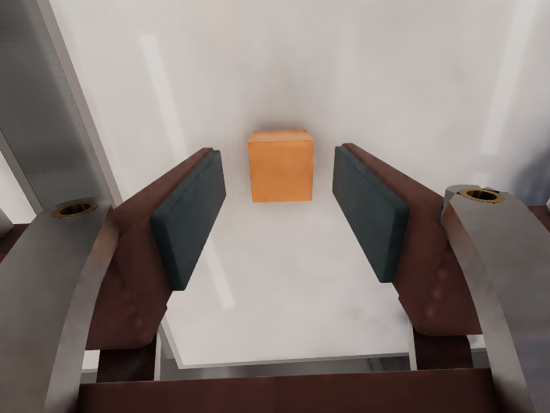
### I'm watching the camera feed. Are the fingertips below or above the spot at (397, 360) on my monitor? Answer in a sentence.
In the camera image, the fingertips are above the spot at (397, 360).

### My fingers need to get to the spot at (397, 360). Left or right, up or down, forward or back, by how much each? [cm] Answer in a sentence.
In the end effector's own frame, reaching the spot at (397, 360) takes a move of 10.2 cm to the right, 18.0 cm down and 3.4 cm forward.

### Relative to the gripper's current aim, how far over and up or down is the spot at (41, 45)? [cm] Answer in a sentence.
To aim the arm at the spot at (41, 45), jog it 10.3 cm to the left and 4.7 cm up.

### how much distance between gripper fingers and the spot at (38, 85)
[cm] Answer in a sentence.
The distance from the fingertips to the spot at (38, 85) is 12.1 cm.

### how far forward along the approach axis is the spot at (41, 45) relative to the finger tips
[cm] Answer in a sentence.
The axial distance from the jaws to the spot at (41, 45) is 3.4 cm.

